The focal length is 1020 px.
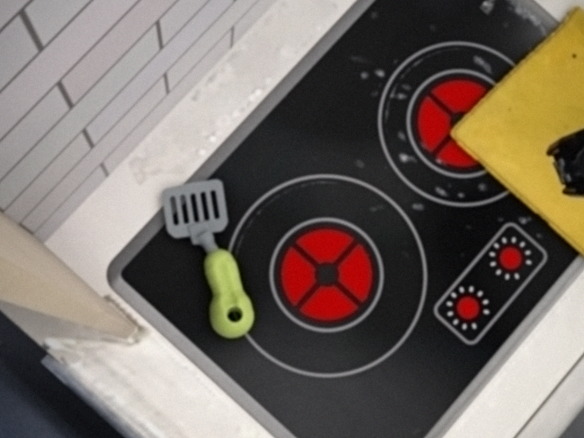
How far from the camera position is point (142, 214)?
0.56 meters

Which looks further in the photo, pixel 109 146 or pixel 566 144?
pixel 109 146

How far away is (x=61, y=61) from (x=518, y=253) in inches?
12.09

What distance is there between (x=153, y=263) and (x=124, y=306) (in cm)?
2.8

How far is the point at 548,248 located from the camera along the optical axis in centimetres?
57.5

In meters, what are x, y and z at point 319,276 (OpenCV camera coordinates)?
(0.015, 0.032, 0.562)

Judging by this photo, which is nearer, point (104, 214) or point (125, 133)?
point (125, 133)

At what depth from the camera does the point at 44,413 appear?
0.58 m

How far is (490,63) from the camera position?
58.8cm

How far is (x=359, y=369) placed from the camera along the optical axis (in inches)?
21.92

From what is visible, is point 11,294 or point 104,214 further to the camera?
point 104,214

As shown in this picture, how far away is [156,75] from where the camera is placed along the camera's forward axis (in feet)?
1.59

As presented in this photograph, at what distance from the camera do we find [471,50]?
0.59 m

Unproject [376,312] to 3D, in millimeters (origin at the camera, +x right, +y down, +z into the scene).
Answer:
(47, 52, 562)

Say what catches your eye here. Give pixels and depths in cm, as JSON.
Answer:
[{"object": "spatula", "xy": [220, 286], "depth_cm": 54.0}]

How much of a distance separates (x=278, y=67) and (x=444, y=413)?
214 mm

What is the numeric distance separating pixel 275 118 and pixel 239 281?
0.315 feet

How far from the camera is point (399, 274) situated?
56.6 cm
